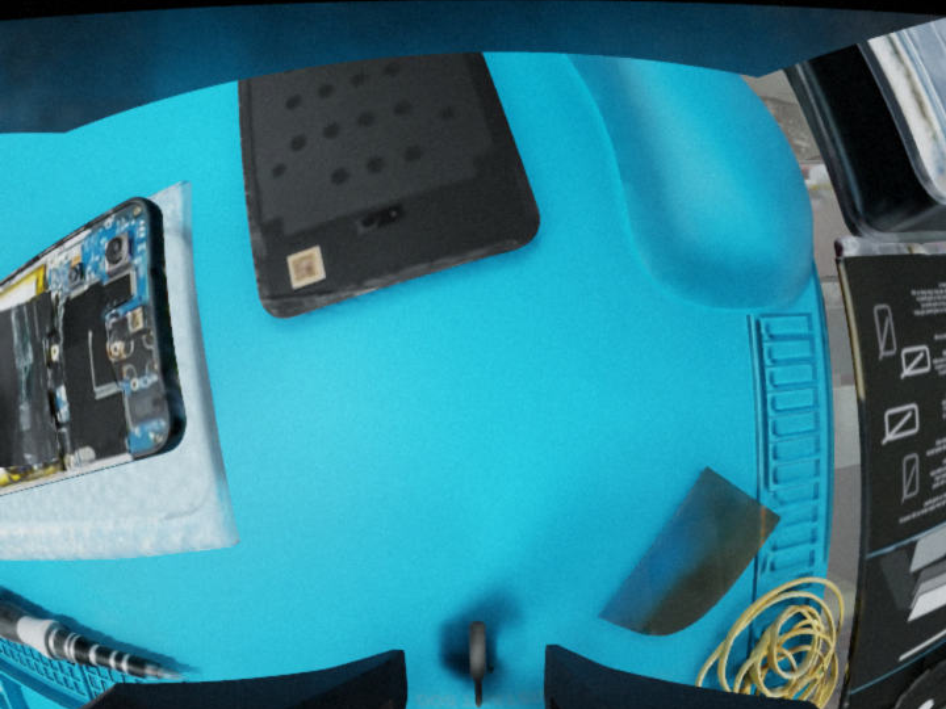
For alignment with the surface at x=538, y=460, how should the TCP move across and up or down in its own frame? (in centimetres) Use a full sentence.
To center the surface at x=538, y=460 on the tool axis, the gripper moves 1.5 centimetres right and 5.1 centimetres up.

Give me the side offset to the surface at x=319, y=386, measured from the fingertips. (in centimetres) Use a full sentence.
For the fingers to line up with the surface at x=319, y=386, the hand should shift 4.0 centimetres left.

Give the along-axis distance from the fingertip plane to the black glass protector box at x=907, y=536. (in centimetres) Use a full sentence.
Depth-wise, along the approach, the black glass protector box at x=907, y=536 lies in front of the fingers by 0.7 centimetres.

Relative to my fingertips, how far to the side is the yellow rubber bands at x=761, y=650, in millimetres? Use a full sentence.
The left-right offset of the yellow rubber bands at x=761, y=650 with respect to the end effector is 78 millimetres right.

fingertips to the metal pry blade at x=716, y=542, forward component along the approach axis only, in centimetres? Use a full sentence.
The axial distance from the jaws to the metal pry blade at x=716, y=542 is 1.3 centimetres.

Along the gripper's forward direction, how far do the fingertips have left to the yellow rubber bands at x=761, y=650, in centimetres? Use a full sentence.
Along the tool axis, the yellow rubber bands at x=761, y=650 sits beyond the tool tip by 0.7 centimetres.

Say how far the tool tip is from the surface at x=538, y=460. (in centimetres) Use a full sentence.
The surface at x=538, y=460 is located 5.5 centimetres from the end effector's fingertips.

